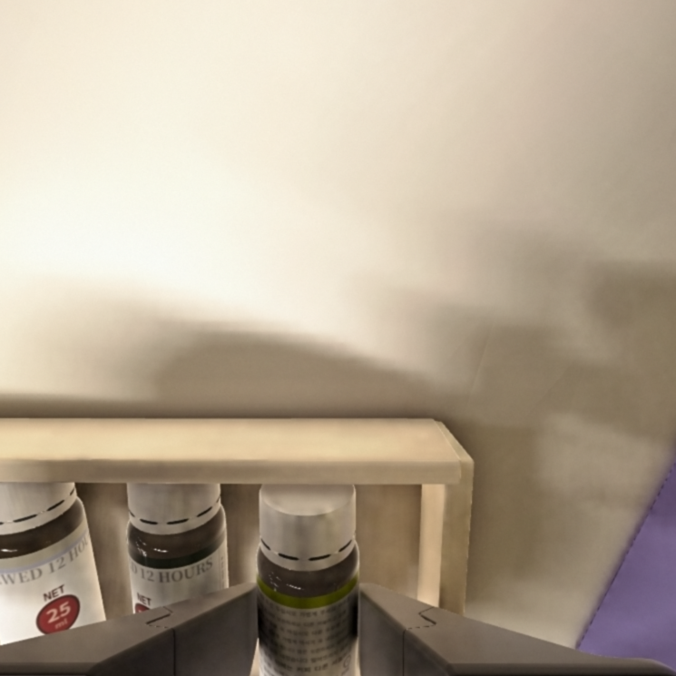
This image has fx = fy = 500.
1. how far away is the spot at pixel (311, 21) from the camera in this shot
A: 11 cm
B: 8 cm
A
2. What is the Euclidean distance between the spot at pixel (311, 21) and the spot at pixel (116, 40)?
A: 4 cm
B: 9 cm
C: 6 cm
A
3. Can you tell how far the spot at pixel (7, 196) is from the camera?
A: 32 cm
B: 12 cm
C: 7 cm
D: 20 cm
B
4. What depth would a depth sensor at the camera report for the spot at pixel (501, 90)?
A: 24 cm
B: 5 cm
C: 11 cm
D: 51 cm
C
5. How far from the camera would you say the spot at pixel (116, 40) is?
A: 3 cm
B: 11 cm
C: 6 cm
B
